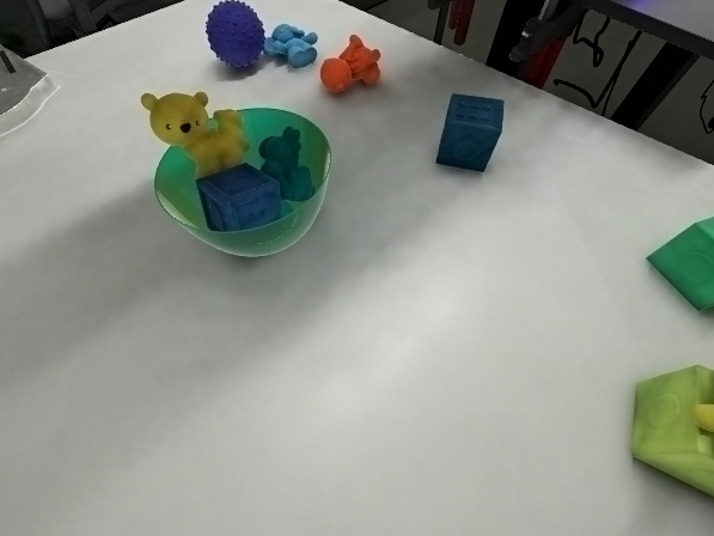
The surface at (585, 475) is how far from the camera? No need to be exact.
Roughly 25 centimeters
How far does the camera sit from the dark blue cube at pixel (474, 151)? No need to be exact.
Roughly 36 centimeters
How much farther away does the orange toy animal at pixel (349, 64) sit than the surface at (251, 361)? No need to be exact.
Roughly 17 centimeters
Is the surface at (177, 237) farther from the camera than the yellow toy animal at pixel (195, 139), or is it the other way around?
The surface at (177, 237)
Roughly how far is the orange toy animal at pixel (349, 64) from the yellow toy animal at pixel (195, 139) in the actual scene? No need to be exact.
Roughly 27 centimeters
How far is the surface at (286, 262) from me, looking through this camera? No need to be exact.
Roughly 32 centimeters
